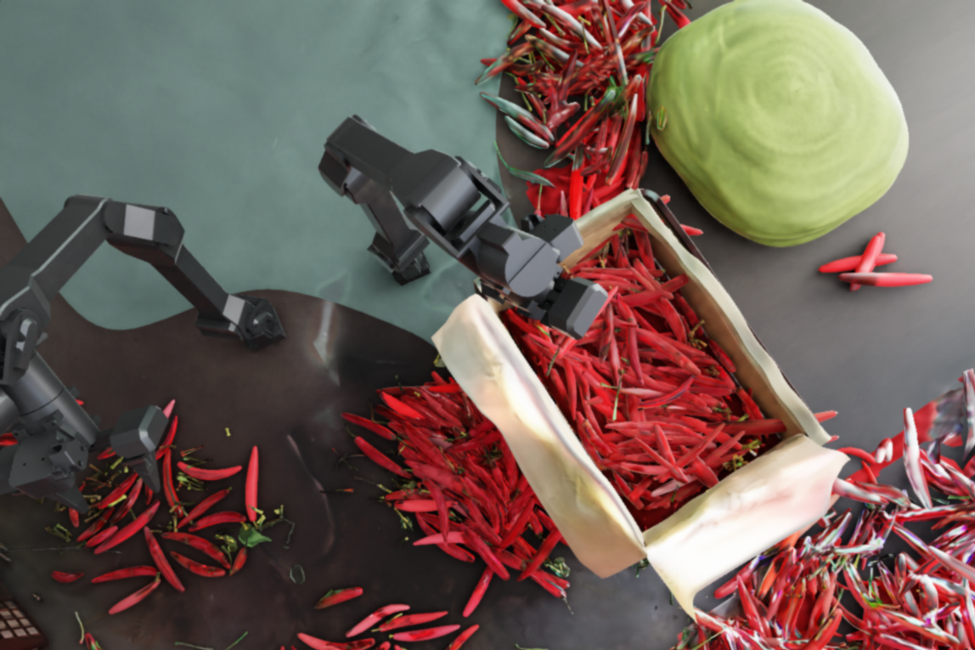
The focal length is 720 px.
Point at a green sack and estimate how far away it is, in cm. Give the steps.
Pixel: (787, 160)
Endpoints: (706, 13), (844, 222)
Apparent size = √((844 - 706)² + (222 - 13)²) = 250 px
True size ≈ 42.4 cm
Distance from the camera = focal length · true size / apparent size = 720 · 42.4 / 250 = 122.1 cm
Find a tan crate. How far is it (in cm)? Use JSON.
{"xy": [735, 507], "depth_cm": 98.2}
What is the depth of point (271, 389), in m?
1.266
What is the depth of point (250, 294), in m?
1.297
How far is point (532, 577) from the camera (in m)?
1.182
